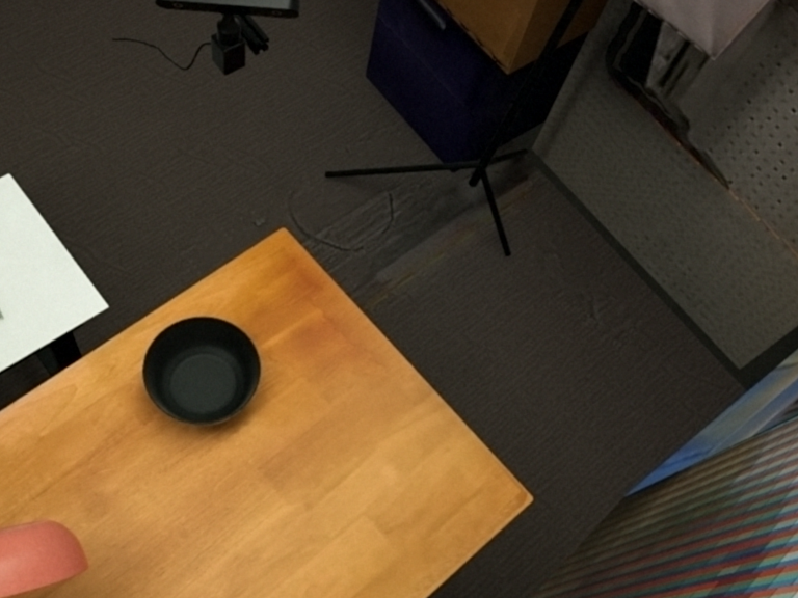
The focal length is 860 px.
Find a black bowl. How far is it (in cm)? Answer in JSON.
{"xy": [209, 385], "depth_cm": 129.6}
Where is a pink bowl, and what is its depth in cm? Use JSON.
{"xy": [47, 543], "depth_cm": 90.9}
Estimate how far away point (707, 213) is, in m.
2.07
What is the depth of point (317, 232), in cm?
230.3
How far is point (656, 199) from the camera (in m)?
2.18
